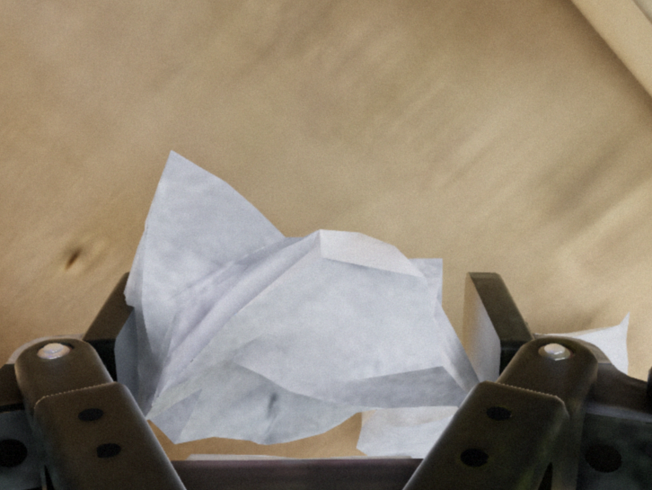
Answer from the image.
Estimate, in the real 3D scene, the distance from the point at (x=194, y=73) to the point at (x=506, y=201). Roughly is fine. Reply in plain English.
The distance is about 4 inches.
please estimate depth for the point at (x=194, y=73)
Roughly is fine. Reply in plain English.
About 9 inches.
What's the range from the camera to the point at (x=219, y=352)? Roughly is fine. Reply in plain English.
It's about 5 inches away.
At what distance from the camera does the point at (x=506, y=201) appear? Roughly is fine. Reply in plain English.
Looks like 10 inches.
